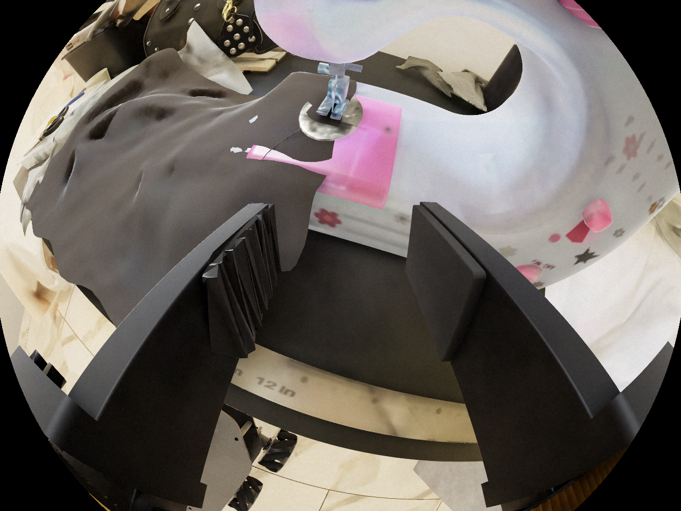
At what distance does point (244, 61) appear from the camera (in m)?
0.271

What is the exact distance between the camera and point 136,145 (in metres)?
0.177

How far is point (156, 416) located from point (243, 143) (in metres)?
0.143

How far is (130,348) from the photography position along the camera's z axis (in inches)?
0.86

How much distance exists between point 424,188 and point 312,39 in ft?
0.323

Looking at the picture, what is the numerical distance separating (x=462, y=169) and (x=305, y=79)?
0.143 m

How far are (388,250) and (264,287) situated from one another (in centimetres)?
12.6

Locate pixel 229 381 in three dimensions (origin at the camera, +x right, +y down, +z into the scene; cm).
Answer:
(-2.7, 3.0, 4.8)

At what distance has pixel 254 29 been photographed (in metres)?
0.203

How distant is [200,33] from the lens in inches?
7.94

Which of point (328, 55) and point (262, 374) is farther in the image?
point (262, 374)

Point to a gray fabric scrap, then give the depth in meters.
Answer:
[464, 88], 0.275 meters

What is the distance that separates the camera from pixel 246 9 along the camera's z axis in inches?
7.10

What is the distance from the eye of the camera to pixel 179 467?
0.86 inches

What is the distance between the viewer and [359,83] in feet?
0.545

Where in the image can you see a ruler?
(325,400)

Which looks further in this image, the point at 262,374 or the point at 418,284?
the point at 262,374

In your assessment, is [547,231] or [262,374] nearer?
[547,231]

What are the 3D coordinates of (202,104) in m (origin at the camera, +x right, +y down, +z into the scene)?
(-0.152, -0.166, 0.194)
